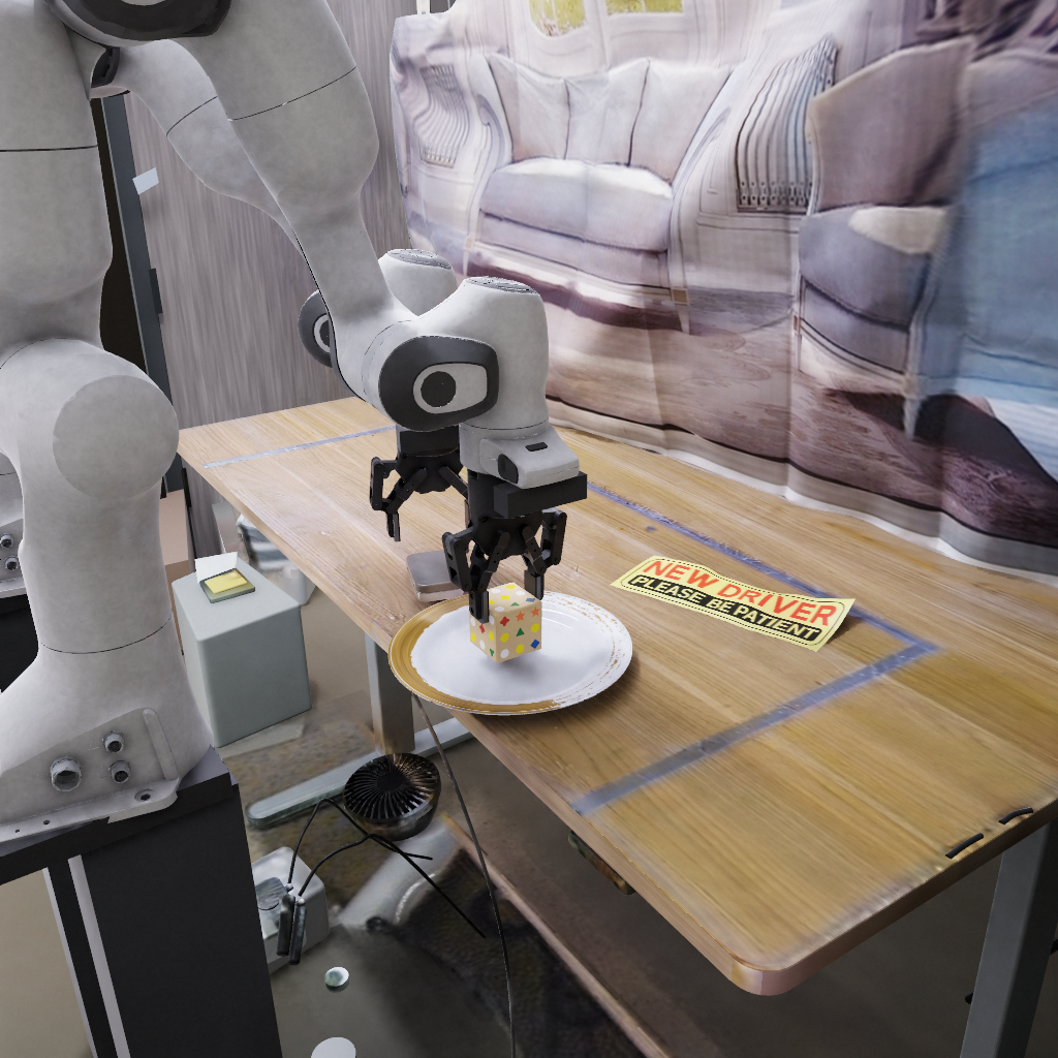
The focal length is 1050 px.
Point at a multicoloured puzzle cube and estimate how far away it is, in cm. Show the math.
Position in the image: (505, 604)
Edges: (505, 584), (505, 660)
Size in the image = 660 - 584 = 76 px
Real size ~ 8.4 cm
Distance = focal length * real size / size in the image = 1050 * 8.4 / 76 = 116.1 cm
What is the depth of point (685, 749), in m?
0.99
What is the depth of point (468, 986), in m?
1.82
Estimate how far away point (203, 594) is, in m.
2.53
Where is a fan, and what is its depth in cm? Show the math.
Position in the image: (378, 807)
Edges: (350, 777), (435, 810)
Size in the image = sqrt((435 - 350)**2 + (810 - 777)**2) = 91 px
Real size ~ 20.1 cm
Distance = focal length * real size / size in the image = 1050 * 20.1 / 91 = 231.9 cm
